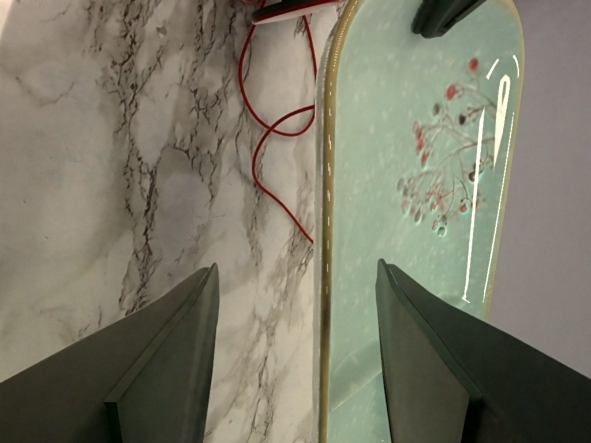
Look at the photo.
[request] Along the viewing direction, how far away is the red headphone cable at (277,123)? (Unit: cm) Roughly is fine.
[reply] 31 centimeters
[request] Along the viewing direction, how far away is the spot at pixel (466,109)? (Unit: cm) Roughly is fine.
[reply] 20 centimeters
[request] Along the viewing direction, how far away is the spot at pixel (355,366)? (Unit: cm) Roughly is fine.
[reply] 18 centimeters
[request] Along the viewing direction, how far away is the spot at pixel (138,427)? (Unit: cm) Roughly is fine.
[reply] 7 centimeters
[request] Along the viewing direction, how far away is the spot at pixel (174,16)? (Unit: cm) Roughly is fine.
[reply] 29 centimeters
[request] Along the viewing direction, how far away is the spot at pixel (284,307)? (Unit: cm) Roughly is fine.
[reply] 41 centimeters
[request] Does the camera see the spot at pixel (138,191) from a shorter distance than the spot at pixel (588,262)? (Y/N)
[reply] Y
